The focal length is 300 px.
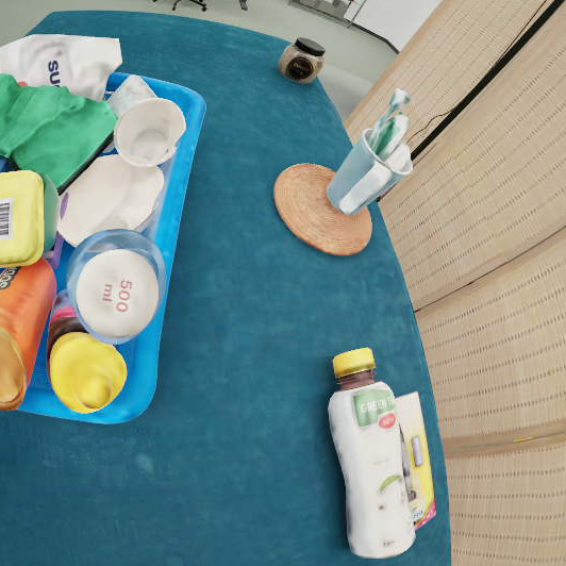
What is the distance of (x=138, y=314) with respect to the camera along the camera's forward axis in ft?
0.342

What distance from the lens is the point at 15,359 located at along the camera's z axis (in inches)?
4.44

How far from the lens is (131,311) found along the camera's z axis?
10.2cm

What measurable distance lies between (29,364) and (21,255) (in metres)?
0.084

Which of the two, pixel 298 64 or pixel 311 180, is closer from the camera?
pixel 311 180

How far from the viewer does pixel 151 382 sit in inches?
6.84

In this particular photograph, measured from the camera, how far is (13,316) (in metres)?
0.120

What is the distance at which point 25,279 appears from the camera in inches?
6.23

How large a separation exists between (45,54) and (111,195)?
18.7cm

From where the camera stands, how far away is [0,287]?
0.433 ft

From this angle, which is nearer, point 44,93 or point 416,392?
point 44,93

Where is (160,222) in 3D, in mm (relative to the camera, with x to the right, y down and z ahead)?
(-95, -46, 220)

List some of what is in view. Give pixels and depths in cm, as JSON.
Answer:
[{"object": "glass jar", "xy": [297, 68], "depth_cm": 51.9}, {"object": "brown round woven coaster", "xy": [293, 184], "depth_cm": 40.1}, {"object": "green cloth", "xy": [18, 120], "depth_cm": 18.6}, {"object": "white bottle", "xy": [389, 521], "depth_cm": 20.9}, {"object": "orange can", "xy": [13, 332], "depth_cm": 11.4}]

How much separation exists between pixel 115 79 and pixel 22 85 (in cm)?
11.5

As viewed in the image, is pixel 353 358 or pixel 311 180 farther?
pixel 311 180

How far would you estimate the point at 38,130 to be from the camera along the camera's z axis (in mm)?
203

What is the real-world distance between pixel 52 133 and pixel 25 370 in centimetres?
24.1

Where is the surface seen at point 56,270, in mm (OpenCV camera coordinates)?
(-216, -9, 236)
